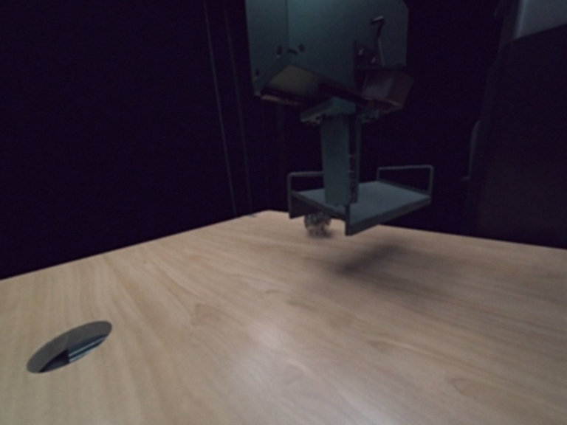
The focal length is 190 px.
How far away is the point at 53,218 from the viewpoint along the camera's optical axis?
35.26 inches

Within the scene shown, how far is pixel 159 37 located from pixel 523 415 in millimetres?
1850

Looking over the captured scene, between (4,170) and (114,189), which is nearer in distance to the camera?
(4,170)

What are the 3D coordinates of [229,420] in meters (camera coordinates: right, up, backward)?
(-0.031, -0.120, -0.108)

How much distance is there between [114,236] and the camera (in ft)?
3.562

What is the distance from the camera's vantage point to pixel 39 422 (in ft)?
0.360

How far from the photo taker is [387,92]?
12.2 centimetres

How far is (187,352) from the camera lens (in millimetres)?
150

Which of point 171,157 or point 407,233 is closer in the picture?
point 407,233

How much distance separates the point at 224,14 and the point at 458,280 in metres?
1.971

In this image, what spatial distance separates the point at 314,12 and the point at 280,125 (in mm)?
1607

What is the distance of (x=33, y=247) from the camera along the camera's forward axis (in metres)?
0.864

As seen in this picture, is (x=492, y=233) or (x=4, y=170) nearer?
(x=492, y=233)

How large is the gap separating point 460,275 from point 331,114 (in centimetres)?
26.5

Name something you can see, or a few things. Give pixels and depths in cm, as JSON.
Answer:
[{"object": "dark grey stand", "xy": [373, 209], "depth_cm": 22.1}]

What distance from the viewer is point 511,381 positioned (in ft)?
0.398

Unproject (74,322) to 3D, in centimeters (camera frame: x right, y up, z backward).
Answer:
(-20.9, -11.0, -18.6)

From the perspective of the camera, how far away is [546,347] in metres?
0.142
